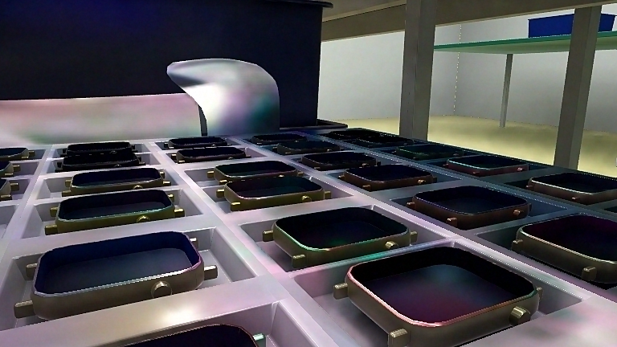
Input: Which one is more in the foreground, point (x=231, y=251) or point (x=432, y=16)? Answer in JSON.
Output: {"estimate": "point (x=231, y=251)"}
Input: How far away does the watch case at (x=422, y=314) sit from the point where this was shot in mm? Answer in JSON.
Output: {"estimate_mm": 115}
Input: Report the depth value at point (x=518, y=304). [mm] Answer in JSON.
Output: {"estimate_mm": 112}
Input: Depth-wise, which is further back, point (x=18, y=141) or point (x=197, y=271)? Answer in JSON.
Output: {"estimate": "point (x=18, y=141)"}
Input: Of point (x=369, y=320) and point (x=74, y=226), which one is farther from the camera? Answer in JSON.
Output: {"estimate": "point (x=74, y=226)"}
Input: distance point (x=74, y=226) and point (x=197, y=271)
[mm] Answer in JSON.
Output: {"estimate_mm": 72}
